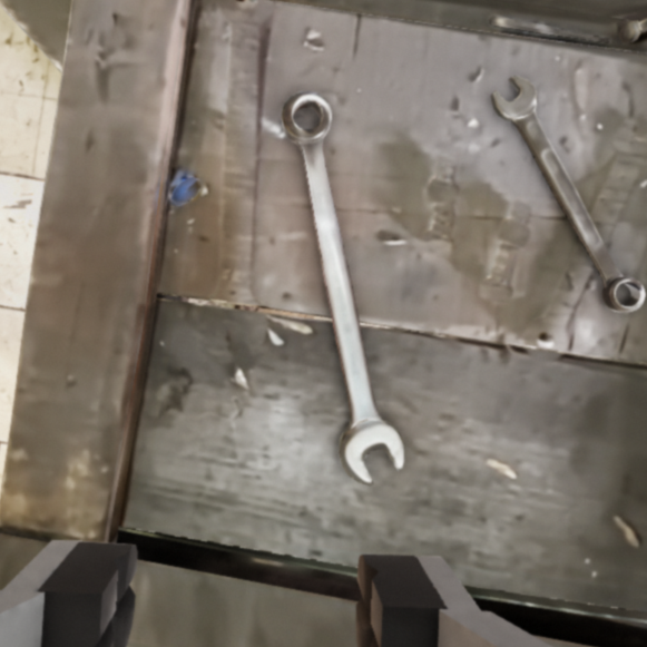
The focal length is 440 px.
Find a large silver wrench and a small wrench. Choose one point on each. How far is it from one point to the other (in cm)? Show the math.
Large silver wrench: pixel (351, 350), depth: about 27.4 cm
Small wrench: pixel (528, 101), depth: about 28.0 cm
Difference across the image: about 19.5 cm
Depth difference = 28.0 - 27.4 = 0.6 cm
Total distance = sqrt(difference across the image^2 + depth difference^2) = sqrt(19.5^2 + 0.6^2) = 19.5 cm
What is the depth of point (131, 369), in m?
0.262
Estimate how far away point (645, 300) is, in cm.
28.2
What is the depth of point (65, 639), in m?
0.063
